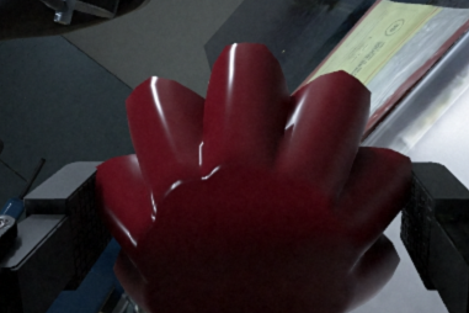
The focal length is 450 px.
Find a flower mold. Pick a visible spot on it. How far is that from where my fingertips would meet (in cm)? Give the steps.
Where the fingertips would meet: pixel (255, 205), depth ≈ 9.3 cm
Flower mold: pixel (284, 210), depth ≈ 7.1 cm
Forward = object depth - fingertip depth = 7.1 - 9.3 = -2.2 cm
Right of the fingertips ≈ 0.6 cm
Down from the fingertips ≈ -0.5 cm
Distance = √(forward² + right² + down²) = √((-2.2)² + 0.6² + (-0.5)²) = 2.3 cm
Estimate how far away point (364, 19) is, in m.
0.592
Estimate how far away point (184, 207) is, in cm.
7.1
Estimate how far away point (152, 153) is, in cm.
7.5
